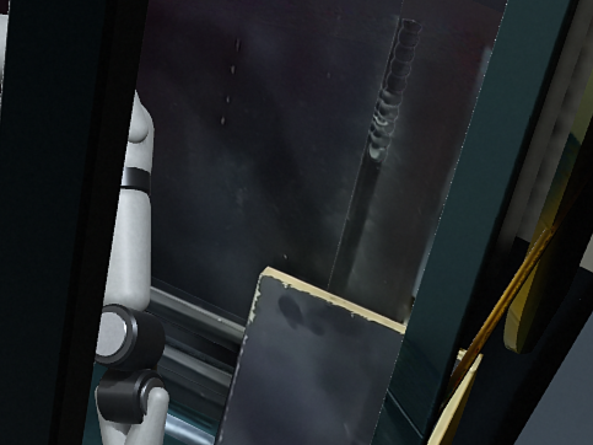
how far away is point (x=244, y=90) from the camera in this shot
Report lengths in meters. Return JSON. -> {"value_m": 2.45}
i need the depth for point (x=371, y=212)
Report lengths in meters. Return JSON. -> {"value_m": 2.46}
Compute the depth of point (x=383, y=7) in camera coordinates. Report lengths in meters. Return JSON. -> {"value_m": 2.29}
So how far away from us is point (x=474, y=257) in this picture in meters? Return JSON. -> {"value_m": 1.98}
Depth of point (x=244, y=111) from the viewer in meters? Return JSON. -> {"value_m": 2.47}
Estimate how far from the lens point (x=257, y=371) is. Report lengths in meters. Return JSON. -> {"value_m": 2.67}
